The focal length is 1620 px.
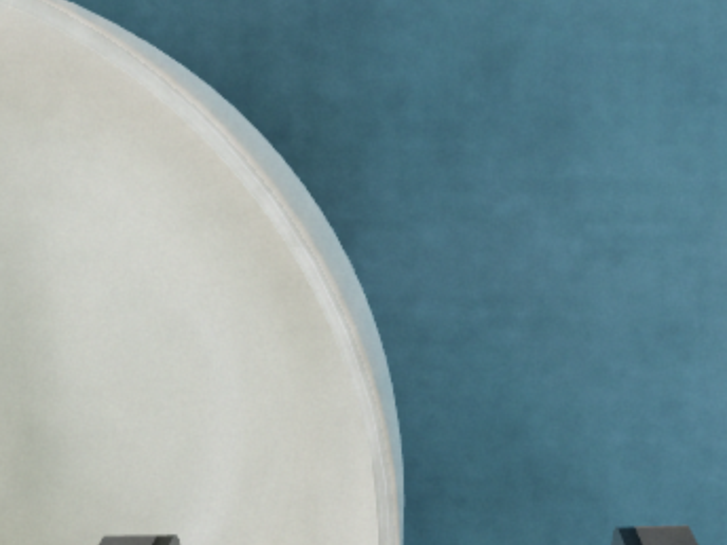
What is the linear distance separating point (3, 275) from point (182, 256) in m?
0.027

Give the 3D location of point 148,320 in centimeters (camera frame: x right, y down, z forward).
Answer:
(-2.9, 0.7, 22.2)

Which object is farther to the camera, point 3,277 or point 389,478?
point 3,277

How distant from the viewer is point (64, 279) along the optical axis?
224 millimetres

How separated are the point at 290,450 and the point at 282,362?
0.039 ft

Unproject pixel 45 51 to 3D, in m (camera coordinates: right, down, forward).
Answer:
(-0.039, -0.027, 0.199)

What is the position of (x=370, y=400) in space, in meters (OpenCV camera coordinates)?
(0.001, 0.013, 0.160)

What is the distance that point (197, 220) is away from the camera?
8.41 inches

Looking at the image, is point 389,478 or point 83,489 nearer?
point 389,478

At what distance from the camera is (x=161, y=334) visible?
22.2cm

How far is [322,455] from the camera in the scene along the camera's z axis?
8.27 inches

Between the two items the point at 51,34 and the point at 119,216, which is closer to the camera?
the point at 51,34

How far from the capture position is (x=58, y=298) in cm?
22.5

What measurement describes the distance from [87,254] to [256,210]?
0.031m

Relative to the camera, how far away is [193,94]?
0.525 ft

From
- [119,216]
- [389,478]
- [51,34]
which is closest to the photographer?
[389,478]

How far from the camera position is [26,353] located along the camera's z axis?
228 mm

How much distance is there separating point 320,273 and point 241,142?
0.015 m

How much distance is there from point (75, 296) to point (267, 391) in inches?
1.21

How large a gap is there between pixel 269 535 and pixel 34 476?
3.7 cm

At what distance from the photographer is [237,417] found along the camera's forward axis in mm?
220

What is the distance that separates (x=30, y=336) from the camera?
227mm

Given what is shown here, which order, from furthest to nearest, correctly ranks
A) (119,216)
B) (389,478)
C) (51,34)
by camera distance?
(119,216)
(51,34)
(389,478)
